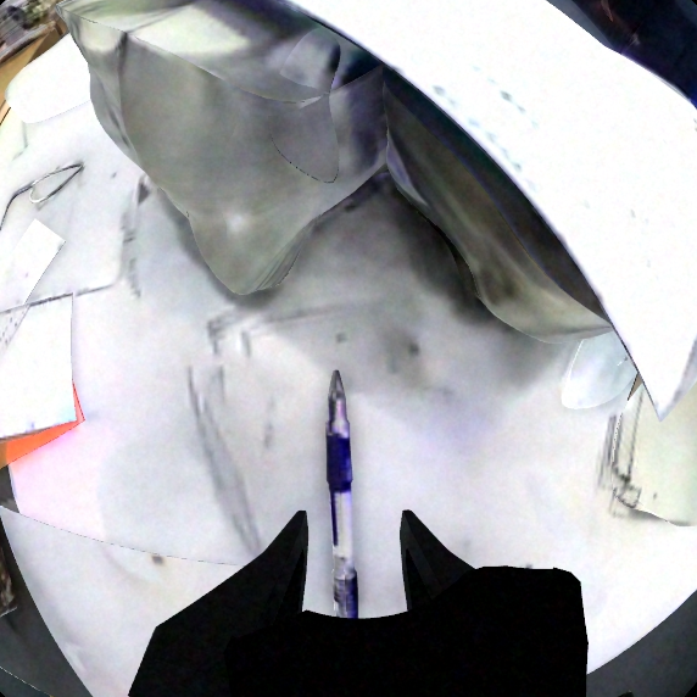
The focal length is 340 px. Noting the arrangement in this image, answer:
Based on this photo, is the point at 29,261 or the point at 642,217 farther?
the point at 29,261

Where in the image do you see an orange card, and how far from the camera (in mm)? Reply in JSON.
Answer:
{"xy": [0, 457], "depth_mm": 145}

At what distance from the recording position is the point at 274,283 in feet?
0.569

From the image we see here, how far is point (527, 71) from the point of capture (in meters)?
0.061

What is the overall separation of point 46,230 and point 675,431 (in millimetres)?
501

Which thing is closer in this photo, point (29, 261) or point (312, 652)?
point (312, 652)

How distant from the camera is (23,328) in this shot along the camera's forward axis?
15.9 centimetres

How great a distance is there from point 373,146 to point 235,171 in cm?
7.2

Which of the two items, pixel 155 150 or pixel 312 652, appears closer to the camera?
pixel 312 652

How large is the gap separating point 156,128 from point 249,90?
1.03 inches

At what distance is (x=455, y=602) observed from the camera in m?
0.013

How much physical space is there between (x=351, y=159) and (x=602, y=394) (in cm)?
20.1

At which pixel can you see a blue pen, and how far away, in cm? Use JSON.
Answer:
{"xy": [334, 473], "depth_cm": 15.3}

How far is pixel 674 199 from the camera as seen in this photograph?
74mm

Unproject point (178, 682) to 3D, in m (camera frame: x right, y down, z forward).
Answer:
(-0.029, 0.057, 0.031)

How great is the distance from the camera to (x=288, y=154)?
77 mm

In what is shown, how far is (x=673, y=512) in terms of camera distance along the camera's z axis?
0.154 metres

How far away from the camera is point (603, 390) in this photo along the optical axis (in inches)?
6.86

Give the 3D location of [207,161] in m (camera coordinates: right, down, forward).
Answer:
(-0.039, -0.051, 0.077)
